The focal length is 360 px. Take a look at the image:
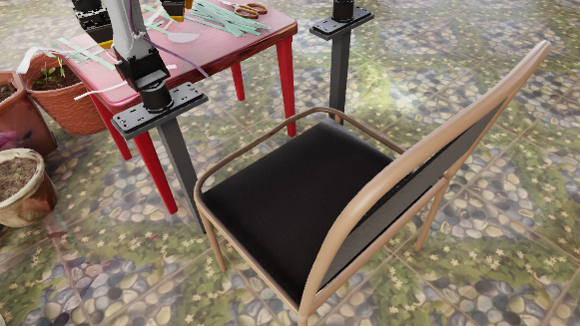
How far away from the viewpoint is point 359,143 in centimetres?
103.2

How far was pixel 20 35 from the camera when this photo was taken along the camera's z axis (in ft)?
7.373

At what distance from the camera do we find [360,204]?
1.195ft

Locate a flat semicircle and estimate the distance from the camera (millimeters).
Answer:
(184,36), 1114 millimeters

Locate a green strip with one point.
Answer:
(218, 18)

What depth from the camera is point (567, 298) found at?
3.315 ft

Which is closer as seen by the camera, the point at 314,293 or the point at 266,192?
the point at 314,293

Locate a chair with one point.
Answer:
(332, 187)

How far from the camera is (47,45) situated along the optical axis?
2.148 meters

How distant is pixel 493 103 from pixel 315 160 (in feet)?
2.012

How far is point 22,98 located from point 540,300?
5.965 feet

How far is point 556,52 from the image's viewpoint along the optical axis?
1887 millimetres

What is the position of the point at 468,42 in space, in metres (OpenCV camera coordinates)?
(0.994, -0.670, 1.991)

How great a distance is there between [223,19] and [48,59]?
90.0cm

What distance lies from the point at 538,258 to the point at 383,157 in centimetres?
60.3

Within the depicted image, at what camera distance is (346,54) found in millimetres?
1192

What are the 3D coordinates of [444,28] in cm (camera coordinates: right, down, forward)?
(91.1, -79.1, 211.0)

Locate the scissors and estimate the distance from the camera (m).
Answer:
(247,6), 1.221 m

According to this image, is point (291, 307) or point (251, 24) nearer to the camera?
point (291, 307)

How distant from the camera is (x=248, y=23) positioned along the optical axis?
3.738 ft

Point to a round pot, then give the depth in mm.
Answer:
(26, 200), 1189 mm

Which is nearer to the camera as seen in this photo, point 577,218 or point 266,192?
point 266,192
